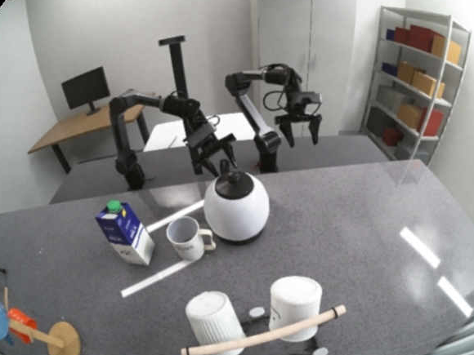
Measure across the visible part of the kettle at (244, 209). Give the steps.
True size ≈ 15.6 cm
Edges: (205, 214), (268, 206)
Size in the image = √((268 − 205)² + (214 − 206)²) = 64 px
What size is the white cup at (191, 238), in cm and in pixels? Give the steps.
True size ≈ 11.7 cm
Edges: (177, 217), (203, 254)
Size in the image = √((203 − 177)² + (254 − 217)²) = 45 px
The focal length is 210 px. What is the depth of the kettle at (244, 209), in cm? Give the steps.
Depth = focal length × true size / size in the image = 210 × 15.6 / 64 = 51.2 cm
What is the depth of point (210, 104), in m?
2.276
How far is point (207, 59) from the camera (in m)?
1.908
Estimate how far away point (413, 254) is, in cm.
49.6
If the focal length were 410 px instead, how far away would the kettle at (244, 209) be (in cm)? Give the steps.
Depth = focal length × true size / size in the image = 410 × 15.6 / 64 = 99.9 cm
